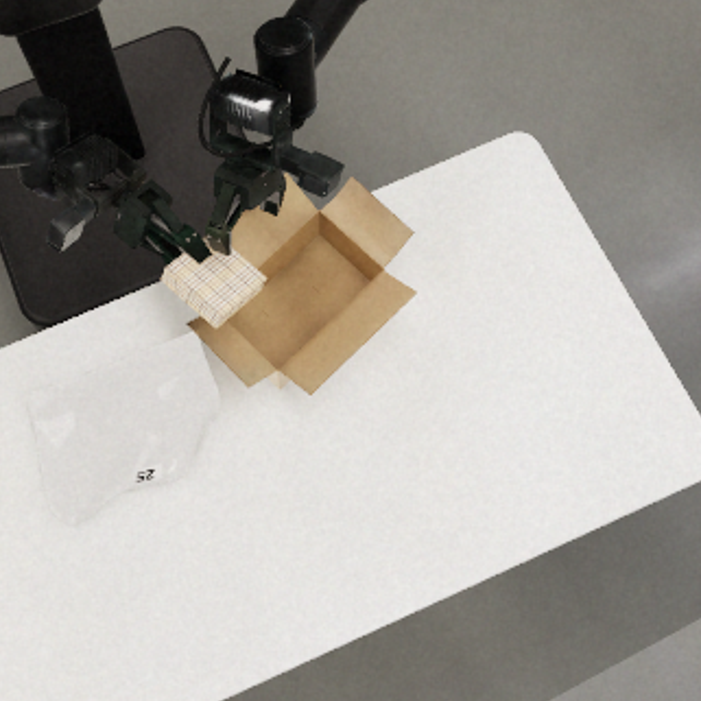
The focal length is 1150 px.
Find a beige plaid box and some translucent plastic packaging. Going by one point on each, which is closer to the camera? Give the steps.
Beige plaid box: pixel (210, 291), depth ≈ 151.4 cm
Translucent plastic packaging: pixel (132, 398), depth ≈ 171.6 cm
Compare the depths: 151.4 < 171.6
Closer to the camera: beige plaid box
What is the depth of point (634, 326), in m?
1.712
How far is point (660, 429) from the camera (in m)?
1.655
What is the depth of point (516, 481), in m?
1.642
